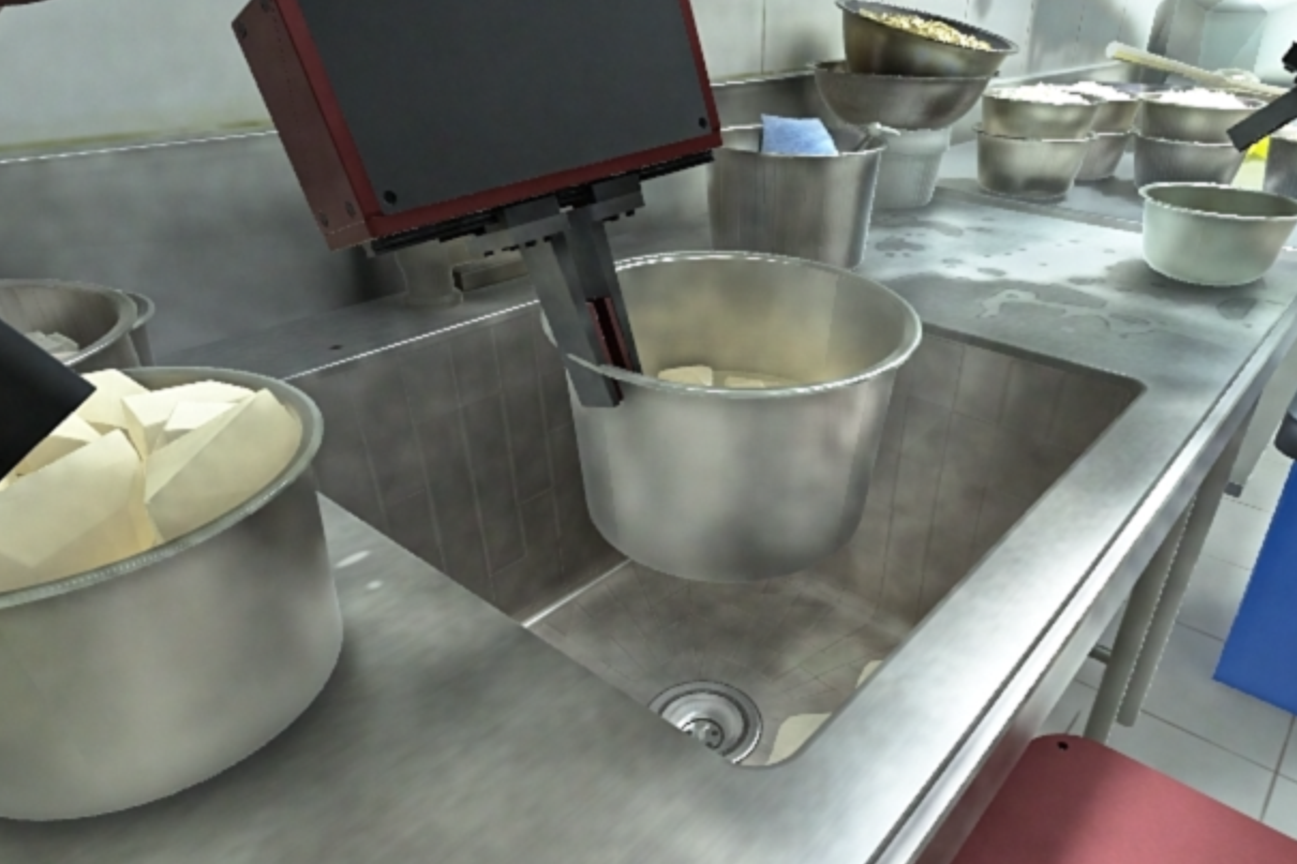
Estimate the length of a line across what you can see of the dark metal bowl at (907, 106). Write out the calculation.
Actual size ≈ 20.4 cm
Edges: (819, 91), (977, 102)
Size in pixels = sqrt((977 - 819)^2 + (102 - 91)^2) = 158 px
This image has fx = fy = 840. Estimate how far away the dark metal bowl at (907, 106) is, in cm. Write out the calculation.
Distance = focal length * actual size / size in pixels = 840 * 20.4 / 158 = 108.5 cm
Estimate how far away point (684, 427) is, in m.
0.346
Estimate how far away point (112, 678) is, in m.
0.278
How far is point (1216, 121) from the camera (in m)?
1.160
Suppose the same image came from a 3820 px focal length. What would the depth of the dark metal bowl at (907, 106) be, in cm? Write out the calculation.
Distance = focal length * actual size / size in pixels = 3820 * 20.4 / 158 = 493.2 cm
